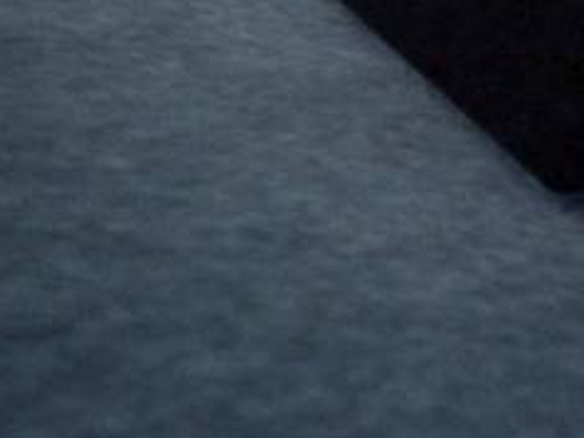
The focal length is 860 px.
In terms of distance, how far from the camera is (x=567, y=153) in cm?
57.2

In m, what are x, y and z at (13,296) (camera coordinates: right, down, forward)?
(-0.118, 0.033, 0.356)

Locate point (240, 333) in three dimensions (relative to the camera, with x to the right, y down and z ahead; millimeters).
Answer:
(-24, 51, 385)

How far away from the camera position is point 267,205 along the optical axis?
1.563 ft

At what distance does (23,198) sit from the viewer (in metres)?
0.411

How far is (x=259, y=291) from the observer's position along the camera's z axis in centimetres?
41.3

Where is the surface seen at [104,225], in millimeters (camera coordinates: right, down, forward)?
(-92, 3, 415)

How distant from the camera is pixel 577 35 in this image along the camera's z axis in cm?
55.9

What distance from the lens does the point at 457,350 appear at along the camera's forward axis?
1.401 ft

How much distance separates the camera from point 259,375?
0.368 m

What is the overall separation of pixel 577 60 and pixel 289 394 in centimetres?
31.7

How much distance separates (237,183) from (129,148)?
0.064 m

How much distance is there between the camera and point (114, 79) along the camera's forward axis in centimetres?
53.7

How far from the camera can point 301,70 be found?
64.0 cm

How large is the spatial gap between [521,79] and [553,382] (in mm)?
242
